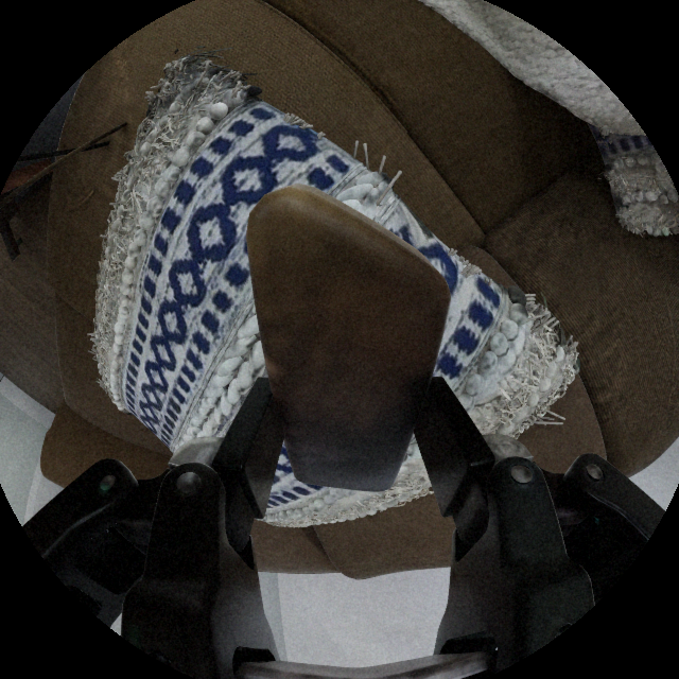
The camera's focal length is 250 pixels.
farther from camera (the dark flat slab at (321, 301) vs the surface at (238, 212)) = the surface at (238, 212)
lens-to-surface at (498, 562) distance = 0.8in
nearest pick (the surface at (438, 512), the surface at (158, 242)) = the surface at (158, 242)
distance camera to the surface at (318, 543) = 15.9in
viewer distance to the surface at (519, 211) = 10.8in
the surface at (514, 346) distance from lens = 6.0in
